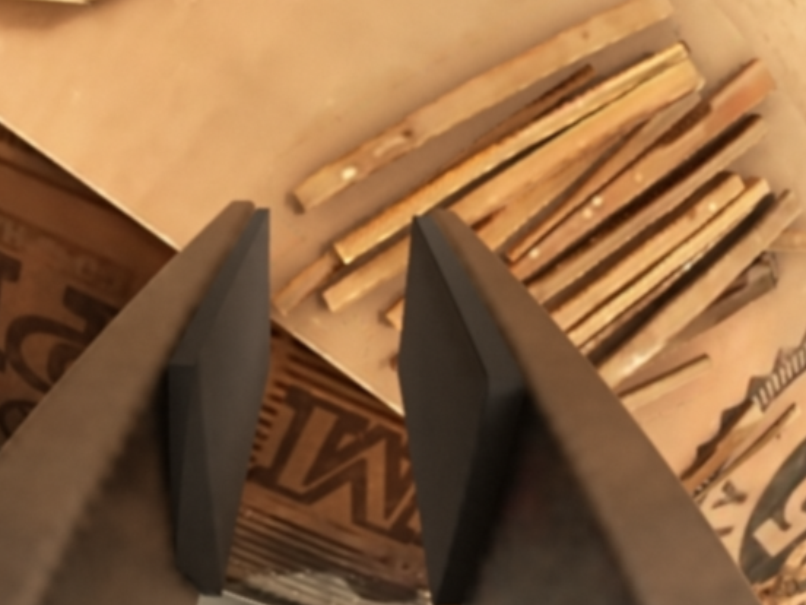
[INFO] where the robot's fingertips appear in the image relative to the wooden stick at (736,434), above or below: above
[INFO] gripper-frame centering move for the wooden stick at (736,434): 14 centimeters to the right and 6 centimeters down
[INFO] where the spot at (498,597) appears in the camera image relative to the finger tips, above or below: below
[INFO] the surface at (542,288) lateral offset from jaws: 5 centimeters to the right
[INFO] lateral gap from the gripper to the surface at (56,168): 9 centimeters to the left
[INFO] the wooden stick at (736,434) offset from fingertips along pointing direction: 4 centimeters
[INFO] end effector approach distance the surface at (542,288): 5 centimeters
